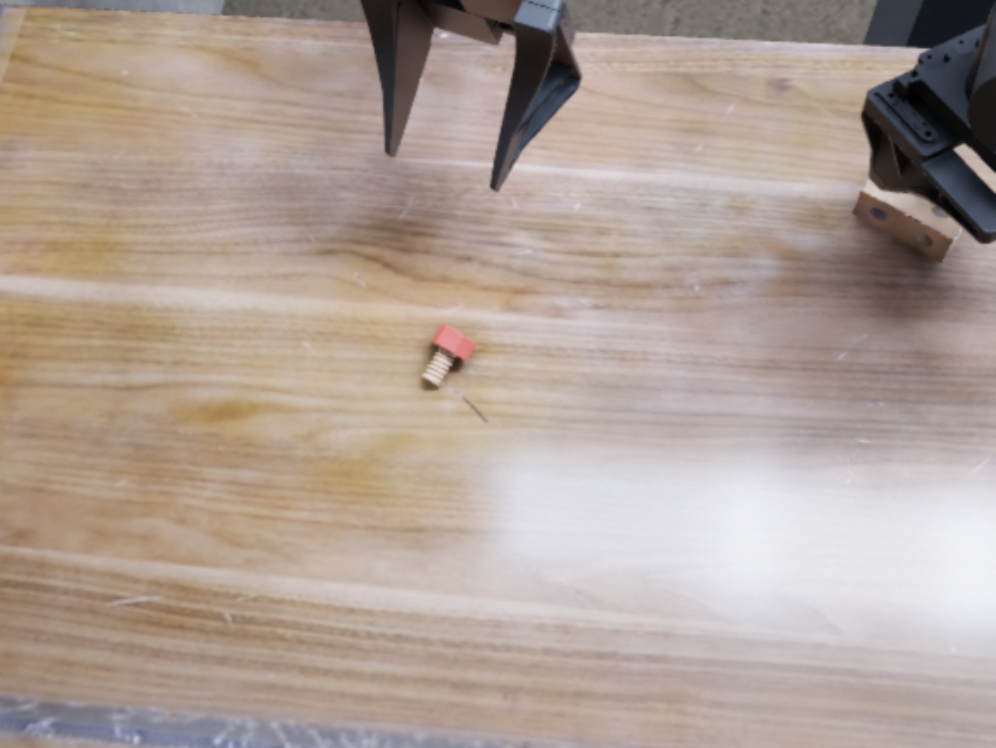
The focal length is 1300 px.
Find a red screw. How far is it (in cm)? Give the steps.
Pixel: (451, 348)
Endpoints: (430, 381), (459, 333)
Apparent span = √((459 - 430)² + (381 - 333)²) = 56 px
Actual span ≈ 3.4 cm
Distance = focal length · actual span / apparent span = 1300 · 3.4 / 56 = 78.9 cm
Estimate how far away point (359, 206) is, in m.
0.845
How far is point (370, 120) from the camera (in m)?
0.872
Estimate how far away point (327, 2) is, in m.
2.009
